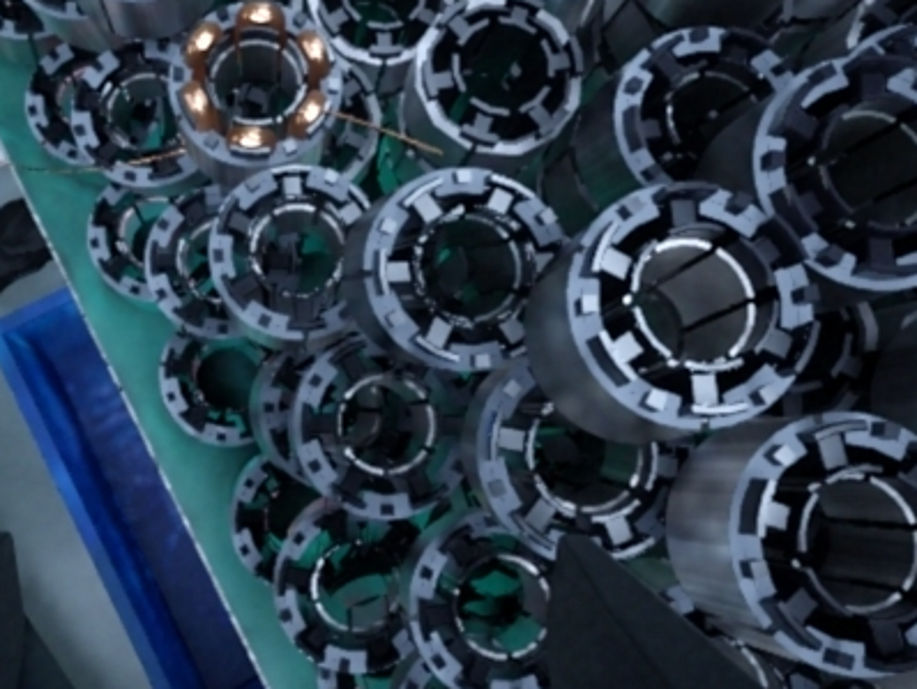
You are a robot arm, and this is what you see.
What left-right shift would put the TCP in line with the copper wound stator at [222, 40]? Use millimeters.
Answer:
Left by 16 millimeters.
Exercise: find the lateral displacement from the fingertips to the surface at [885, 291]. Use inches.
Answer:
Right by 3.6 inches.
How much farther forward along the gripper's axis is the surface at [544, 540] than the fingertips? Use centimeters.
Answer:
Around 6.0 centimeters.
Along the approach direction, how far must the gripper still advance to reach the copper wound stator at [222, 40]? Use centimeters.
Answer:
Around 14.5 centimeters.
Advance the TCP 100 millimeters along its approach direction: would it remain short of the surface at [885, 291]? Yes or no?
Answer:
No.
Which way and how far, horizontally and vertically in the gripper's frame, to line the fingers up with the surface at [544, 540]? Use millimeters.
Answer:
Right by 42 millimeters, then down by 48 millimeters.
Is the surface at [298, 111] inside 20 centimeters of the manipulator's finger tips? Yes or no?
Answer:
Yes.
